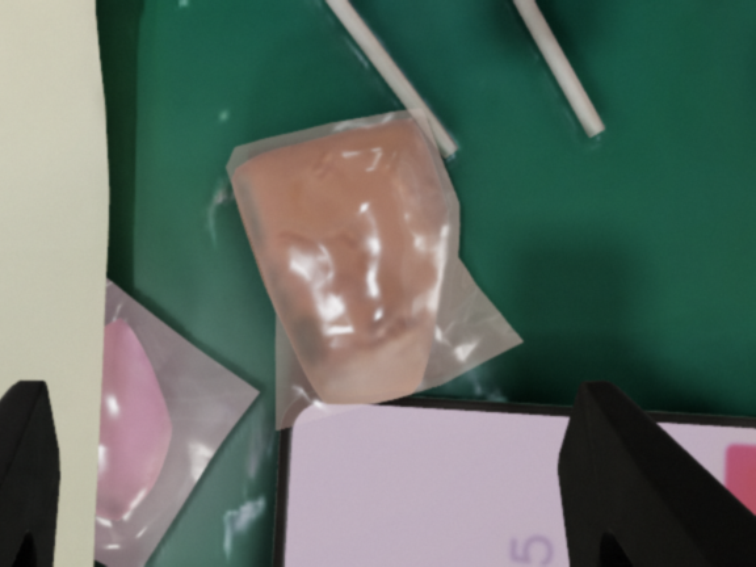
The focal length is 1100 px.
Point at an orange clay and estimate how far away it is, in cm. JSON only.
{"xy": [400, 315], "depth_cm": 25.1}
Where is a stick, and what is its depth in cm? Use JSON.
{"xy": [578, 91], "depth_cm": 27.6}
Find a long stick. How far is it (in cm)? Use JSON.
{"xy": [398, 80], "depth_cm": 27.7}
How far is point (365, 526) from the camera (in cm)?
26.5
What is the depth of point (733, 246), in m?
0.278
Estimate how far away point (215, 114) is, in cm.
28.2
